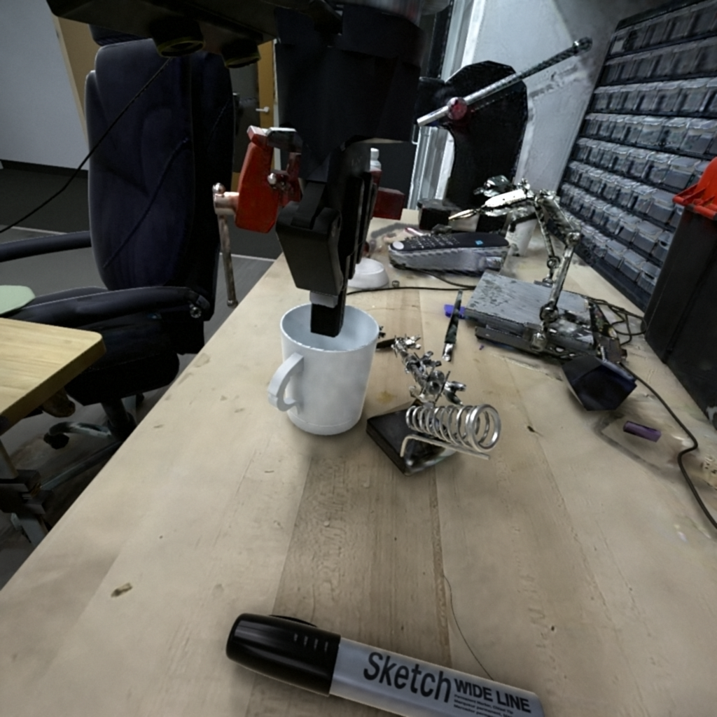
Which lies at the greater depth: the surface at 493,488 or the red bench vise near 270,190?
red bench vise near 270,190
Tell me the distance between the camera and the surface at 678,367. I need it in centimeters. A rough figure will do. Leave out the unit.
42
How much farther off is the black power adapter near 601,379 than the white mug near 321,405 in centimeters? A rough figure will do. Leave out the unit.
6
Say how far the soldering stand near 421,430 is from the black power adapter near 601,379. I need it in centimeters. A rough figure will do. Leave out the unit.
20
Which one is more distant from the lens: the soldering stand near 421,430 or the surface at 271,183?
surface at 271,183
